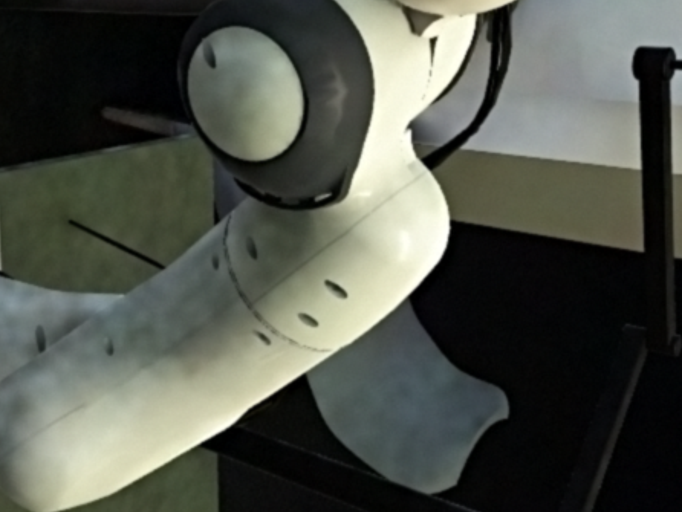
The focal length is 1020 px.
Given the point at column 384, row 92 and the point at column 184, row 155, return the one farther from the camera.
point at column 184, row 155

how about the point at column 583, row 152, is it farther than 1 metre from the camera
Yes.

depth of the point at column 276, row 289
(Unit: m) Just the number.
0.590

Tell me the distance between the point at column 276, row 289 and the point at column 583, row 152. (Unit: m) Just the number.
1.791

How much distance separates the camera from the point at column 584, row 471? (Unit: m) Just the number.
1.180

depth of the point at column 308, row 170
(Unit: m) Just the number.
0.503

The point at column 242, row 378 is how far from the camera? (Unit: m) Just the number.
0.642

